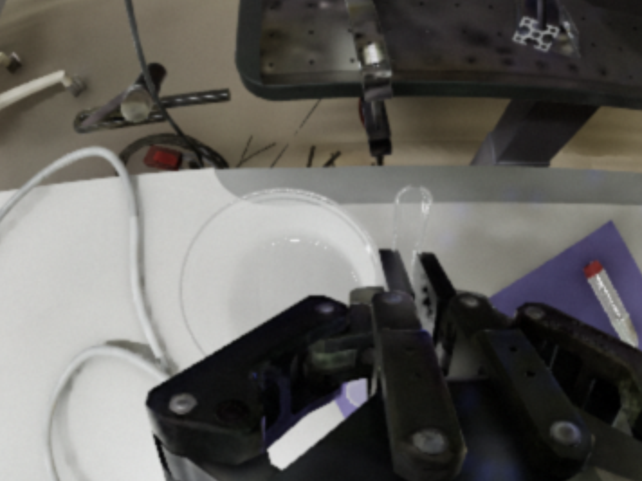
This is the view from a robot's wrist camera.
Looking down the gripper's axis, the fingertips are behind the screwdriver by 4 inches.
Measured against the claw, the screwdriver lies right.
